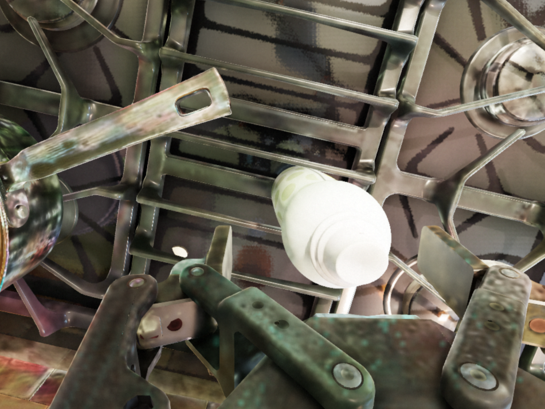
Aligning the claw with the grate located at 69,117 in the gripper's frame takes 19.6 centimetres to the left and 4.2 centimetres up.
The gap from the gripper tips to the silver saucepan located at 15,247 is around 21.3 centimetres.
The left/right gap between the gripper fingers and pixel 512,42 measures 19.4 centimetres to the right.
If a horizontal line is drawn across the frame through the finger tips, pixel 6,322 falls below it.
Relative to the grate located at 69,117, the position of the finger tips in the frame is lower.
